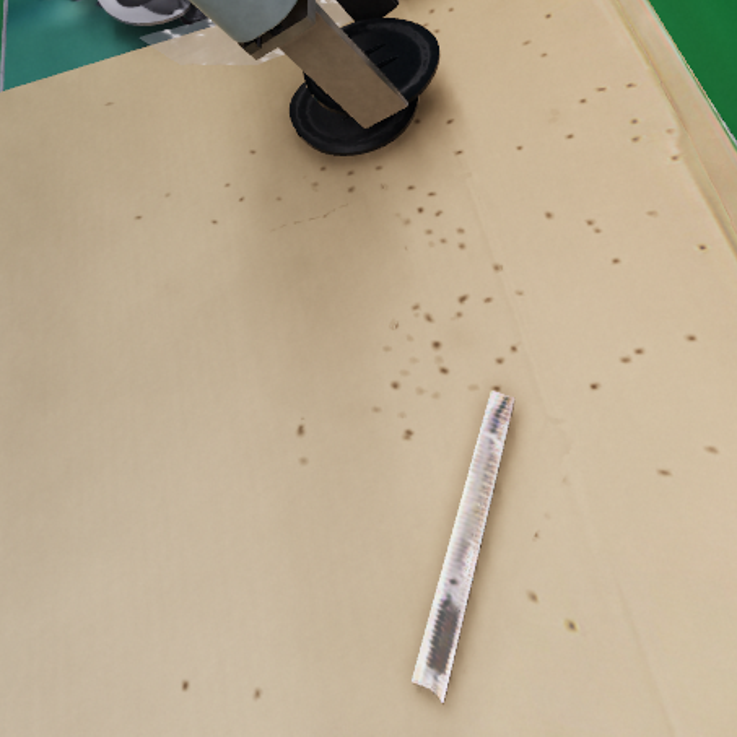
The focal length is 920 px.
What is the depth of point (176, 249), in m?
0.543
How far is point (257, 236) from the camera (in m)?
0.540
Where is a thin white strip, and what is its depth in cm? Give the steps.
Position in the image: (438, 638)
Endpoints: (428, 689), (502, 393)
Span in the image = √((502 − 428)² + (689 − 393)²) = 305 px
Actual span ≈ 13.6 cm
Depth = focal length × actual span ÷ span in the image = 920 × 13.6 ÷ 305 = 41.0 cm
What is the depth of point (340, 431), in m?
0.459
